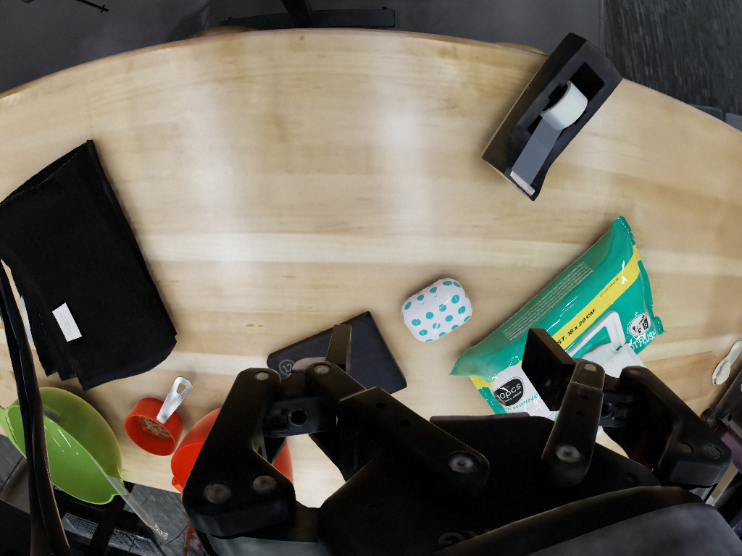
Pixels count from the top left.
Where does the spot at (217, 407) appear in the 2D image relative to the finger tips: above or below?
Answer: below
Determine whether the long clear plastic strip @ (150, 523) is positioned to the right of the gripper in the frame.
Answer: no
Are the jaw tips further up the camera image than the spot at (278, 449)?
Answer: yes
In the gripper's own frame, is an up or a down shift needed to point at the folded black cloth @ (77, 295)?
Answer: down
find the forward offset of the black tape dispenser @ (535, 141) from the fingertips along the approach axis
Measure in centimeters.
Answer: 10.4cm
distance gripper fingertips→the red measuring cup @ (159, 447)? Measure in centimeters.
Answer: 42.3cm
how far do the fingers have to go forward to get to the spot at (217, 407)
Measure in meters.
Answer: 0.181m
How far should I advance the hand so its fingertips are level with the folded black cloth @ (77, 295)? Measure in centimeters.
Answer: 12.7cm
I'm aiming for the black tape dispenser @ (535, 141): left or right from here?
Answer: right
